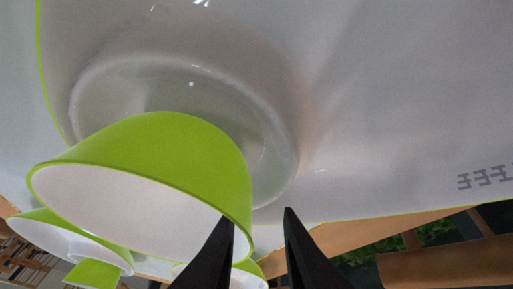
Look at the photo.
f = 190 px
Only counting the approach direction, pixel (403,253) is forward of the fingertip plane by 11 cm.
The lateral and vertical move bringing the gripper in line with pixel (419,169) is 10 cm right and 1 cm up.
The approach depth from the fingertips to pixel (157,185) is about 5 cm.
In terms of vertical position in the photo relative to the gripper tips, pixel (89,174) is further up.
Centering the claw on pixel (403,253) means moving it 25 cm right and 24 cm down.
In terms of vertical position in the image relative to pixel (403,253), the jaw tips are further up.
